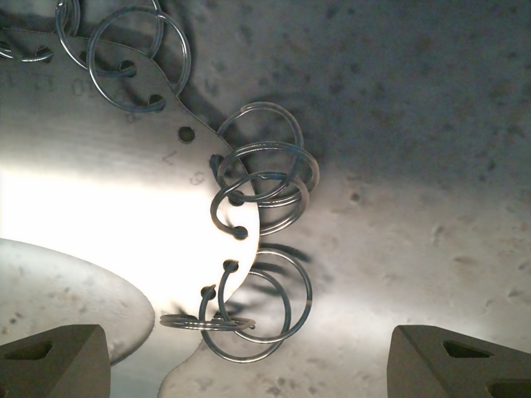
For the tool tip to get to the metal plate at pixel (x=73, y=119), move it 4.0 cm left, 1.7 cm up and 5.7 cm forward.
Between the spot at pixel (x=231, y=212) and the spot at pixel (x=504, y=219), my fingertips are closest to the spot at pixel (x=231, y=212).
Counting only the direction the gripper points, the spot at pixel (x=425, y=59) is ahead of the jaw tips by 5.8 cm.
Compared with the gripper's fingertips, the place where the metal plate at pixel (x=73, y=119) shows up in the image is higher.
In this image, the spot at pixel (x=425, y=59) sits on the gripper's right.
